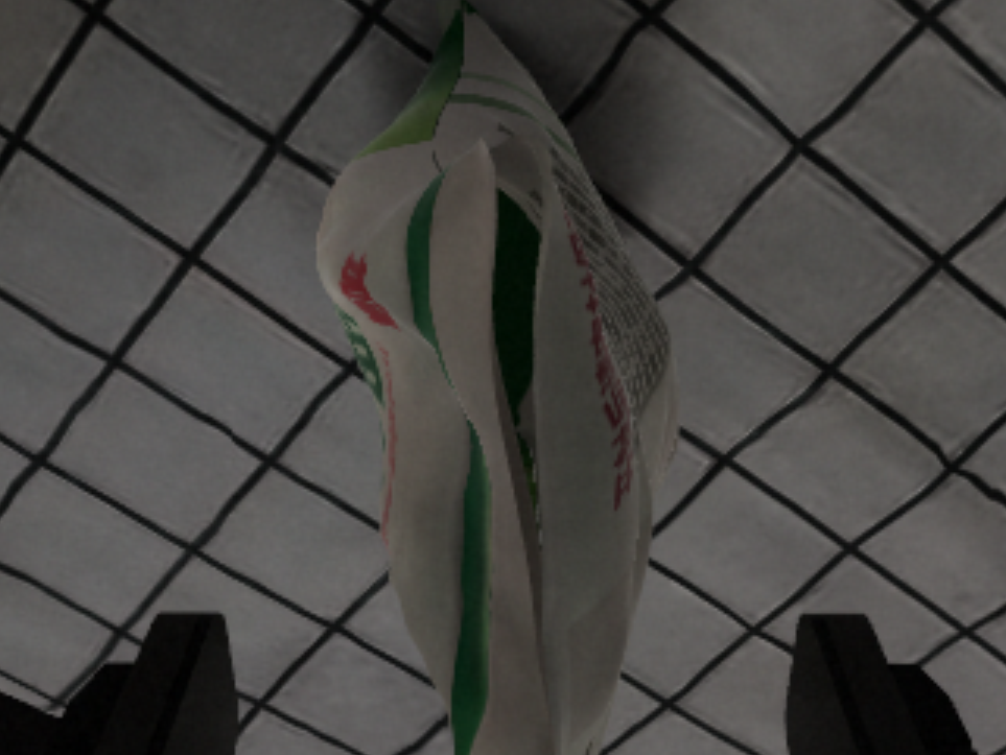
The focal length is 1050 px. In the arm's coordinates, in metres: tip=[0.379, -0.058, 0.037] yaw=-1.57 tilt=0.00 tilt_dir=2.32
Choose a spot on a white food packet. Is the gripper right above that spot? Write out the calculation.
White food packet: at (571, 361)
Going straight down, the gripper lands at: (512, 622)
Gap right in the picture ≈ 0.007 m
Gap up in the picture ≈ 0.036 m
Picture right, in the arm's axes = (cos(yaw), sin(yaw)) = (cos(-1.57), sin(-1.57)) = (0.001, -1.000)
Picture up, in the arm's axes = (-sin(yaw), cos(yaw)) = (1.000, 0.001)
Move = gap right × picture right + gap up × picture up = 0.007 × (0.001, -1.000) + 0.036 × (1.000, 0.001) = (0.036, -0.007) m
Goal = tip + move = (0.379, -0.058) + (0.036, -0.007) = (0.415, -0.065) m
Distance to move = √(0.036² + (-0.007)²) = 0.037 m
Lined up (within 0.02 m)? 0.037 ≥ 0.02, so no
